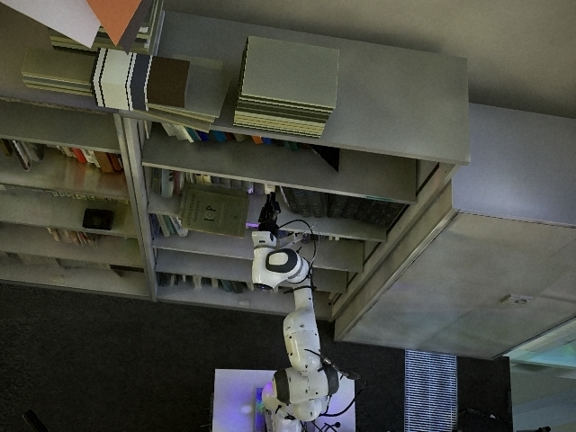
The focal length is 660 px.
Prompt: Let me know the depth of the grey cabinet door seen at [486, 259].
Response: 2.41 m

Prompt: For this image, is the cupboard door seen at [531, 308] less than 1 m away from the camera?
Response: no

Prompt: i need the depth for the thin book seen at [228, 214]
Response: 2.55 m

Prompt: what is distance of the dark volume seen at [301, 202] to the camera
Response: 2.51 m

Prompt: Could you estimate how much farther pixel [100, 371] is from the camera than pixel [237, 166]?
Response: 1.19 m

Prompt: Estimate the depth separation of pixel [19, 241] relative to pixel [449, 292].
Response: 0.42 m

